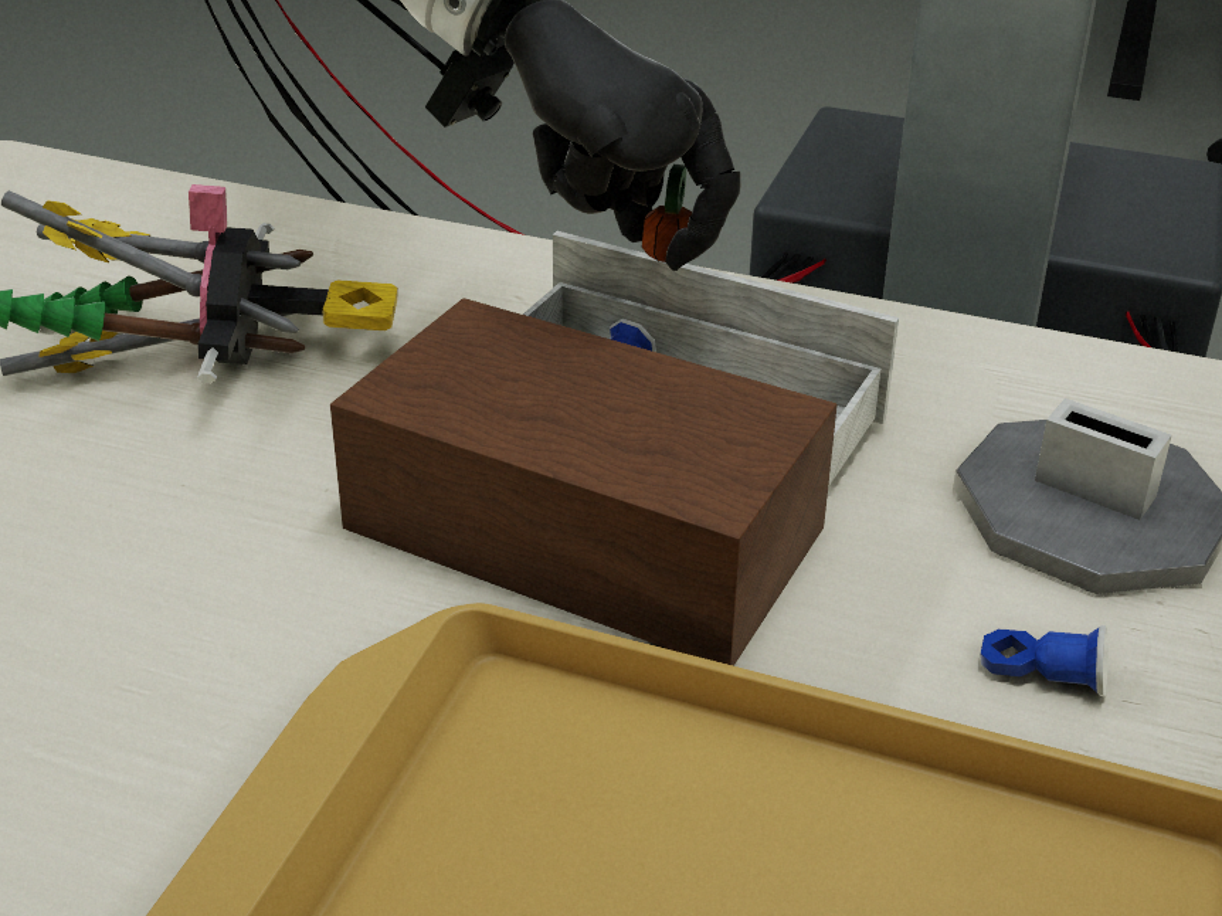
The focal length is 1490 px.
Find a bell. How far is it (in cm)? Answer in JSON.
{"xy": [1049, 655], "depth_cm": 68.2}
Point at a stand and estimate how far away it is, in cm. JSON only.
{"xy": [1086, 533], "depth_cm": 76.5}
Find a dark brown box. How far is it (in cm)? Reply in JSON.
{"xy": [596, 478], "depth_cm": 69.2}
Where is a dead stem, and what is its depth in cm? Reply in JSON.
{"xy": [99, 231], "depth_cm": 88.6}
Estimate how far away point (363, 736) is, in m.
0.623
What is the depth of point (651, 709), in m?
0.669
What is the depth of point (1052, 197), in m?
1.113
